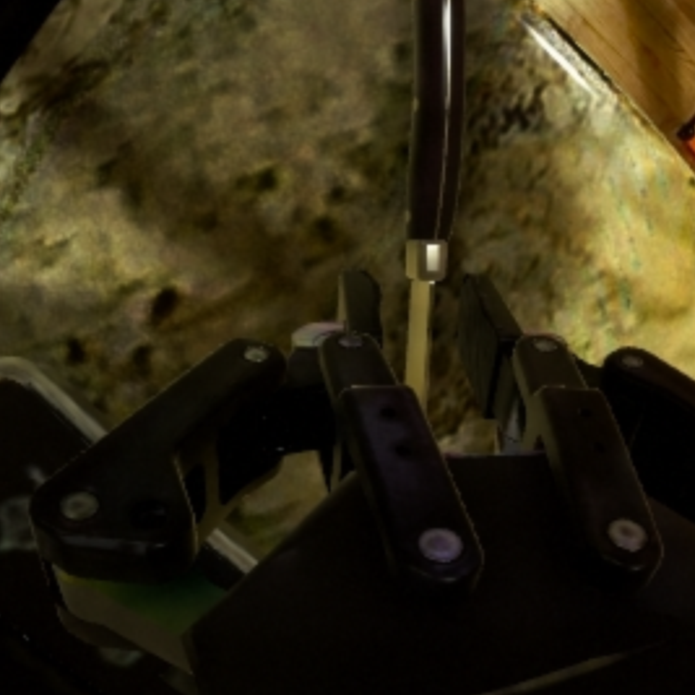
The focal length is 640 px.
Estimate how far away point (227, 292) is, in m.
0.201
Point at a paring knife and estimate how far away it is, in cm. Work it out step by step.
Position in the image: (425, 219)
Edge pixels: (406, 178), (460, 180)
Size in pixels = √((460 - 406)² + (180 - 178)²) = 54 px
Actual size ≈ 1.5 cm
Depth = focal length · actual size / size in pixels = 640 · 1.5 / 54 = 17.8 cm
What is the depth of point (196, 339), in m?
0.205
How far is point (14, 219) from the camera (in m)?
0.200
